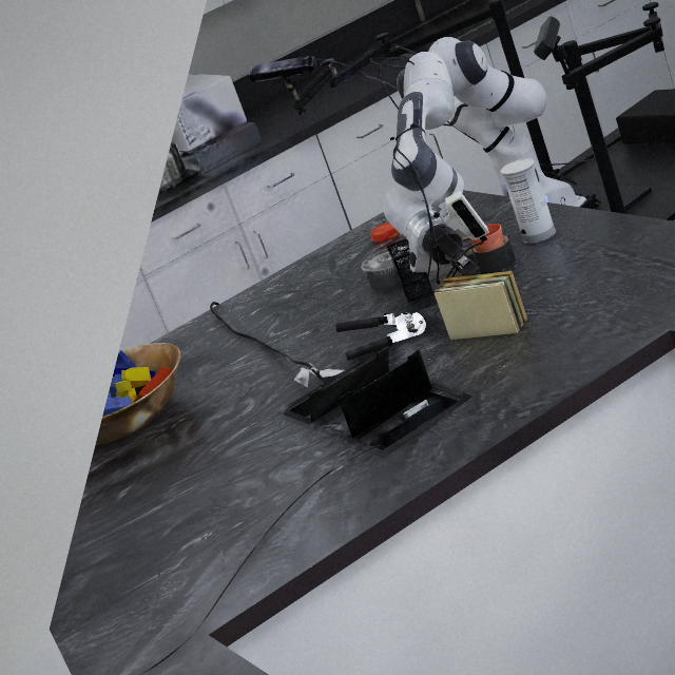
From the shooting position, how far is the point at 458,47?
3.706 m

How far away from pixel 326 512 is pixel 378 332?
2.407 ft

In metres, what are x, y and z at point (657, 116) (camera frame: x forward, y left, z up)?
(4.531, -0.894, 0.617)

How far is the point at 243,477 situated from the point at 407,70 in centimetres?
108.0

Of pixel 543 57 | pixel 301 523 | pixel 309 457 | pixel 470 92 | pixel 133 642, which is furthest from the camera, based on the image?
pixel 470 92

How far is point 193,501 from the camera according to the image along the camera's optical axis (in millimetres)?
3085

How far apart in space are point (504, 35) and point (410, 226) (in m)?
1.244

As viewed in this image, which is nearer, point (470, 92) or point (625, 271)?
point (625, 271)

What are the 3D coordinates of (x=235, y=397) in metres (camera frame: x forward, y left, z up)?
(3.465, 0.217, -0.127)

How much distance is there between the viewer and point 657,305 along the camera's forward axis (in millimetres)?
3160

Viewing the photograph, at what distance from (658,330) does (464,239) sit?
86.2 cm

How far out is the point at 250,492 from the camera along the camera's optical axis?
3.038m

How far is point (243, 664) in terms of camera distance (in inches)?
98.83

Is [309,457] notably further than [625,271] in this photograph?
No

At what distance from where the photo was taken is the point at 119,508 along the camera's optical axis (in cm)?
316.6

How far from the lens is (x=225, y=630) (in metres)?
2.642

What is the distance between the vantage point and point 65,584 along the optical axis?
9.699ft
